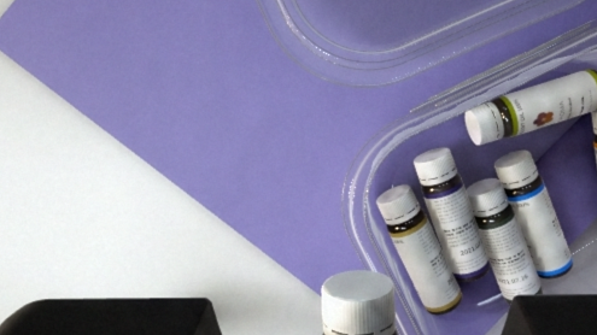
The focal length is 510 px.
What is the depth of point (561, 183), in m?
0.319
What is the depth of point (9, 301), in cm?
28.4
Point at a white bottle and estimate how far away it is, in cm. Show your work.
Position in the image: (537, 206)
Edges: (523, 236), (558, 222)
Size in pixels = sqrt((558 - 523)^2 + (236 - 222)^2) = 38 px
Real size: about 2.1 cm
Distance from the camera = focal length * real size / size in pixels = 510 * 2.1 / 38 = 28.2 cm
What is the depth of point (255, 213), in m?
0.292
